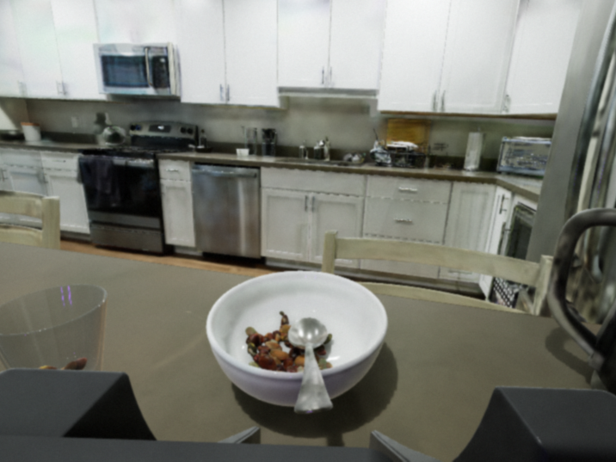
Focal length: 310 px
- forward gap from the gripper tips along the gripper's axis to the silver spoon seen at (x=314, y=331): 17.3 cm
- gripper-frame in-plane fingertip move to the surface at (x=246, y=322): left 8.2 cm, down 5.9 cm
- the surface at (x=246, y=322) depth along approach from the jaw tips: 17.7 cm
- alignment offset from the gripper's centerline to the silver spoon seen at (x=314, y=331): left 1.1 cm, down 6.8 cm
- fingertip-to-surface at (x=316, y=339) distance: 17.3 cm
